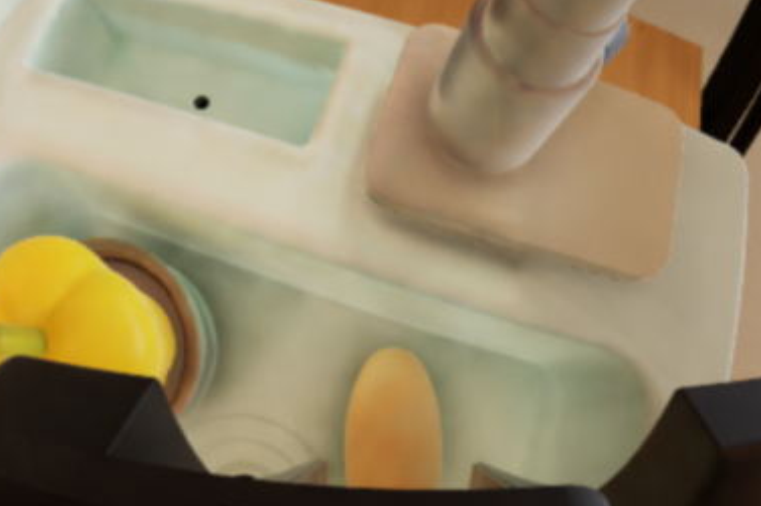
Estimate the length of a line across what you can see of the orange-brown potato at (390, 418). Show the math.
Real span ≈ 2.8 cm
Edge pixels: (347, 418), (440, 418)
Span in pixels = 440 - 347 = 93 px
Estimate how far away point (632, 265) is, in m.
0.13
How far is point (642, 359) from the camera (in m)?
0.14
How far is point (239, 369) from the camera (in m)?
0.18
